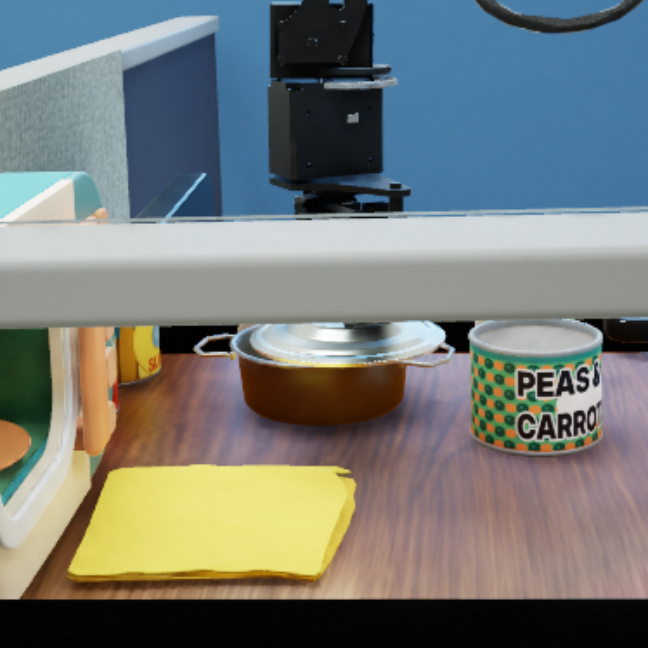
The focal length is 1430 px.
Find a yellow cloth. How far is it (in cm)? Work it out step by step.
Position in the image: (179, 520)
Endpoints: (88, 523), (349, 523)
Span in pixels = 349 - 88 = 261 px
Actual span ≈ 11.1 cm
Distance from the camera = focal length · actual span / span in pixels = 1430 · 11.1 / 261 = 60.8 cm
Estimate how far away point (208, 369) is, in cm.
84.0
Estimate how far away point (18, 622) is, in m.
0.479
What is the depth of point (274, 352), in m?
0.644
